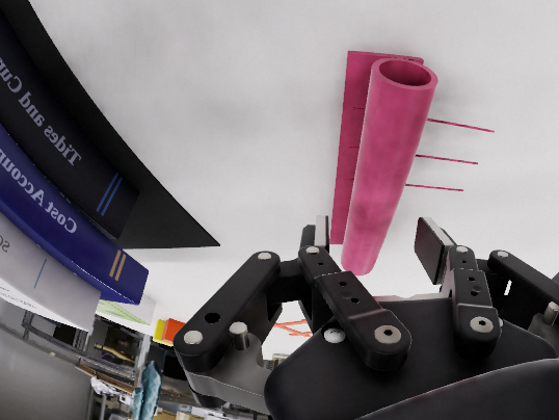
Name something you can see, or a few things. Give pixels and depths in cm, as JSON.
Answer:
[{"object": "white book", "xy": [12, 272], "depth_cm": 13.8}, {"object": "black mat", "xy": [142, 229], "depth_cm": 28.2}, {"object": "dark blue book", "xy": [105, 184], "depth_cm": 19.5}]

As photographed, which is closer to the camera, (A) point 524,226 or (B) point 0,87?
(B) point 0,87

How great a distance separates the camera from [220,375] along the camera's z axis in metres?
0.071

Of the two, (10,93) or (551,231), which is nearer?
(10,93)

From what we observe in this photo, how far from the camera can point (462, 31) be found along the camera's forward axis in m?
0.100

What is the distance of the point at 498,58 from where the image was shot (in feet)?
0.346

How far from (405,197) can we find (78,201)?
22.5 cm

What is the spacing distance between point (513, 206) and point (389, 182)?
5.61 inches

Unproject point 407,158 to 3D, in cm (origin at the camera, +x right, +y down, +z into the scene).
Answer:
(6.0, -2.4, 13.0)

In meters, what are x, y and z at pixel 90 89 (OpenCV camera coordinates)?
(-0.123, -0.070, 0.156)

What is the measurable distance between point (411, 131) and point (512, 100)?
0.075 meters

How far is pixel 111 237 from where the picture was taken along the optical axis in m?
0.202

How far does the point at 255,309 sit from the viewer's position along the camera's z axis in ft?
0.315

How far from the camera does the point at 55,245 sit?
15.7 cm

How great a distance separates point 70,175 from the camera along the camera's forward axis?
16.7 centimetres

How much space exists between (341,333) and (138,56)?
158 mm

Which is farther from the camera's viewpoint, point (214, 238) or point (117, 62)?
point (214, 238)

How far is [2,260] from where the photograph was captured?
0.433 ft
